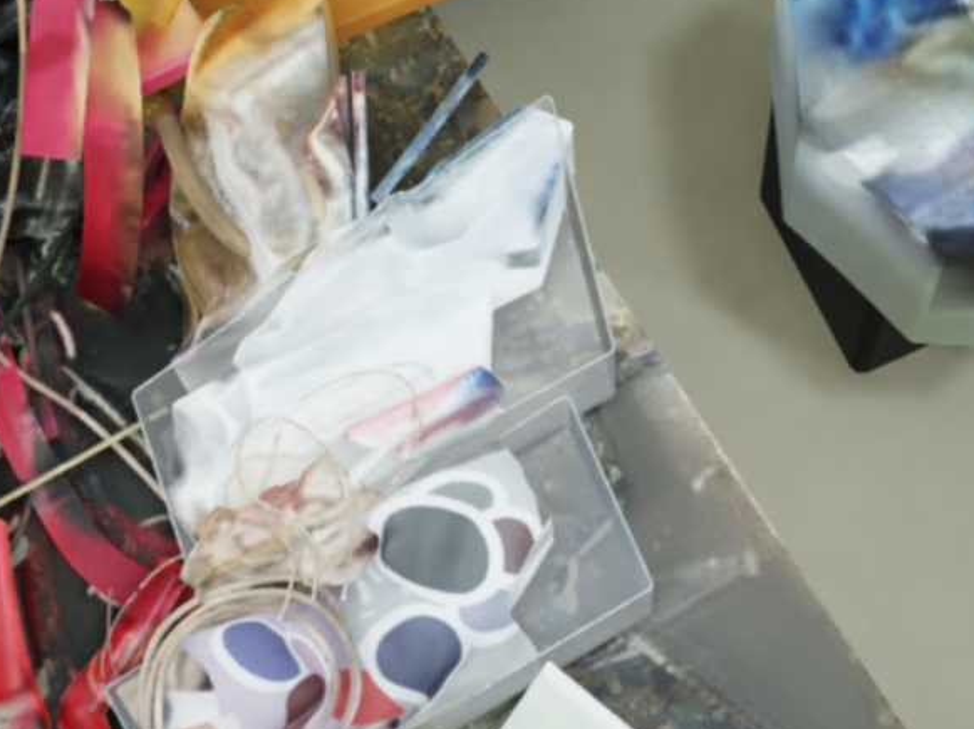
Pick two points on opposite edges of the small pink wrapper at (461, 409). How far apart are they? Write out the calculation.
Actual size ≈ 4.1 cm
Edge pixels: (421, 429), (504, 389)
Size in pixels = √((504 − 421)² + (429 − 389)²) = 92 px
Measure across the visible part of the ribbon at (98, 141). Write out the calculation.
Actual size ≈ 5.8 cm
Edge pixels: (22, 141), (142, 141)
Size in pixels = 142 − 22 = 120 px
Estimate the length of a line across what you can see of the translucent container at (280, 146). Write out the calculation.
Actual size ≈ 9.1 cm
Edge pixels: (172, 173), (368, 161)
Size in pixels = √((368 − 172)² + (173 − 161)²) = 196 px
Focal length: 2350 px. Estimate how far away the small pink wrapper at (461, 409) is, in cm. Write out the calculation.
Depth = focal length × actual size ÷ size in pixels = 2350 × 4.1 ÷ 92 = 104.7 cm
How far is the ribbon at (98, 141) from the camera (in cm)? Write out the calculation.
Depth = focal length × actual size ÷ size in pixels = 2350 × 5.8 ÷ 120 = 113.6 cm
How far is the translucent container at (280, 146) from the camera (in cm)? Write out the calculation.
Depth = focal length × actual size ÷ size in pixels = 2350 × 9.1 ÷ 196 = 109.1 cm
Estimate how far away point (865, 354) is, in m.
1.81
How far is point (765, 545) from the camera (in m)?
1.08
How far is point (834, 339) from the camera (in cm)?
187.7
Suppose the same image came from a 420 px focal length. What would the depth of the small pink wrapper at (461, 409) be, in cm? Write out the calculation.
Depth = focal length × actual size ÷ size in pixels = 420 × 4.1 ÷ 92 = 18.7 cm
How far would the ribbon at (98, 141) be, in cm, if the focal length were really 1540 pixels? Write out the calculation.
Depth = focal length × actual size ÷ size in pixels = 1540 × 5.8 ÷ 120 = 74.4 cm
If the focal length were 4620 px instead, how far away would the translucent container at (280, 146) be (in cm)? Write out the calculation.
Depth = focal length × actual size ÷ size in pixels = 4620 × 9.1 ÷ 196 = 214.5 cm
